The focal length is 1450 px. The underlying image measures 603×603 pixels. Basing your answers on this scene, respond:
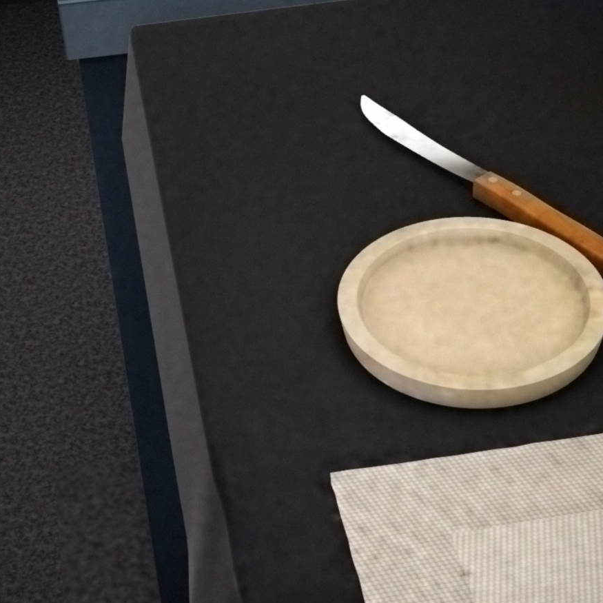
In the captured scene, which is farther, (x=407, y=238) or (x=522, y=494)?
(x=407, y=238)

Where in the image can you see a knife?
[550, 222]

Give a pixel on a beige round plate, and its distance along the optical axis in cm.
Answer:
(453, 306), 69.5 cm

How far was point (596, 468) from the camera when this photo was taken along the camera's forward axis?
619mm

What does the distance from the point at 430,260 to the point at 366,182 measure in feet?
0.284

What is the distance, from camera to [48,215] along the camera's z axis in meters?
2.182

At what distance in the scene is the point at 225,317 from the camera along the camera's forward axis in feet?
2.322

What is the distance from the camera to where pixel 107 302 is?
2017 millimetres

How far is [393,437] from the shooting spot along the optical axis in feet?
2.099

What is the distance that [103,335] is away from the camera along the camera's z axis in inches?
77.21

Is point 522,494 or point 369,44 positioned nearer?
point 522,494

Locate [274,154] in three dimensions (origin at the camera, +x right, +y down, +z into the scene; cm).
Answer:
(-1.5, -8.3, 81.6)

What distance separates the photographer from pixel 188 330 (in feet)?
2.310

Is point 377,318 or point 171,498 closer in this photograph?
point 377,318

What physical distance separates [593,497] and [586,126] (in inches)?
11.37

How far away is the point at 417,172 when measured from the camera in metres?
0.797

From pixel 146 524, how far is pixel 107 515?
0.050 metres

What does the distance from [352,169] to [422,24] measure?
6.64 inches

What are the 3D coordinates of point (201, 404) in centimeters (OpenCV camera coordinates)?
(-4.6, 4.8, 66.4)
